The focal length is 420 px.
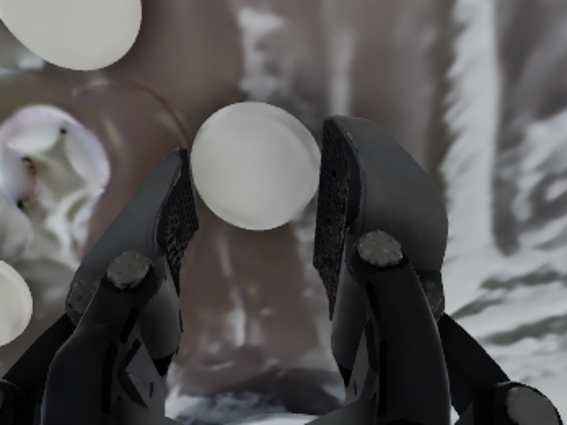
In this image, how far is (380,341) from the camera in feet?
0.24

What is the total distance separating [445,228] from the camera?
8.7 centimetres

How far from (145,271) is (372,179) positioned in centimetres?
4.8

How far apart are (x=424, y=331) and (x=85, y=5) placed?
0.365 feet

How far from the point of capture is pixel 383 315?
7.3cm

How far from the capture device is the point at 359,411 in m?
0.07

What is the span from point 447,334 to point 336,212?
34mm

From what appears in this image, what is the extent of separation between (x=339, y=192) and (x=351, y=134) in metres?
0.01

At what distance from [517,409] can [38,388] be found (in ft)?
0.27

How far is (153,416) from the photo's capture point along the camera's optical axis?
0.07 meters

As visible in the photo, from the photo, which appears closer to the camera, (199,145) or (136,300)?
(136,300)

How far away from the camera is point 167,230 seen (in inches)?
3.93

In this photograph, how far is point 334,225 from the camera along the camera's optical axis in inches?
4.37

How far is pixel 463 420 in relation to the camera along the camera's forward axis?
0.09 meters

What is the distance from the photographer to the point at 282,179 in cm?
12.9

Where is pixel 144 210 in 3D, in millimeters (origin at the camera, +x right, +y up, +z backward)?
(-34, 1, -103)

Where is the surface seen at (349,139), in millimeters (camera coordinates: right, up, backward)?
(14, 16, -92)

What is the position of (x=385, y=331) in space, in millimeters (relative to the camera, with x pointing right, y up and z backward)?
(16, -18, -72)

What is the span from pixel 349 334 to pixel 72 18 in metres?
0.11

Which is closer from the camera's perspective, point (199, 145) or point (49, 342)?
point (49, 342)
